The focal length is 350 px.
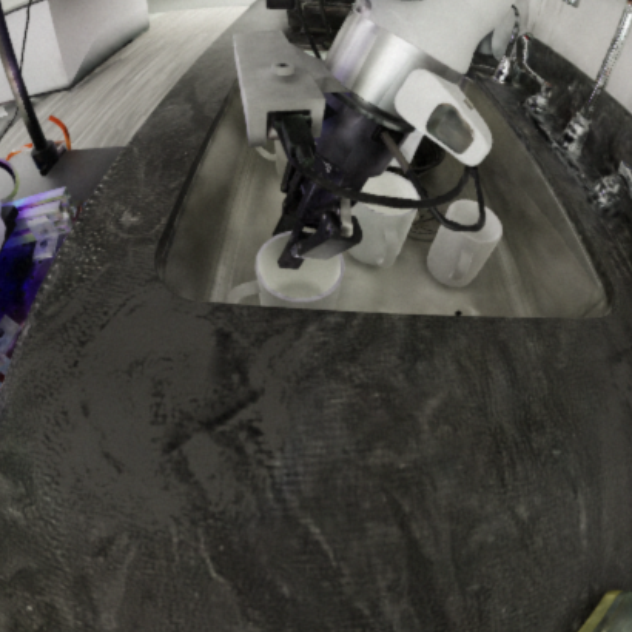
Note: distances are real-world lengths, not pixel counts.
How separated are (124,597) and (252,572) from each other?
2.79 inches

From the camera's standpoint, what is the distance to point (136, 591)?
0.126 metres

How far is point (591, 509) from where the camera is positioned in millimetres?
156

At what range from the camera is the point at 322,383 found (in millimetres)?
194

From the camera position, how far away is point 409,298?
0.405 metres

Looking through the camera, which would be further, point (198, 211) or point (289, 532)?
point (198, 211)

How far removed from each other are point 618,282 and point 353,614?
13.55 inches

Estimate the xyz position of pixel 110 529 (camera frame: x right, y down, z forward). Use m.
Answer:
(-0.105, 0.116, 0.141)

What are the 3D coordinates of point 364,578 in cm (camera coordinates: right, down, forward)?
(2.4, 13.3, 14.2)

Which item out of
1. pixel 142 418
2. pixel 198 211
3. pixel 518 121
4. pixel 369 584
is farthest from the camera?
pixel 518 121

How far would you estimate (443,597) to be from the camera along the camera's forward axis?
13.6 centimetres

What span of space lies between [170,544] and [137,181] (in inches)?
10.94

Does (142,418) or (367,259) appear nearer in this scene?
(142,418)

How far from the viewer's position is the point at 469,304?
406 mm

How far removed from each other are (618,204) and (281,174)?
45.6 cm

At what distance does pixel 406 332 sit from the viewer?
0.702ft

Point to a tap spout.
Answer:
(598, 85)

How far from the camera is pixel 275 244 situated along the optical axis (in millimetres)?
323
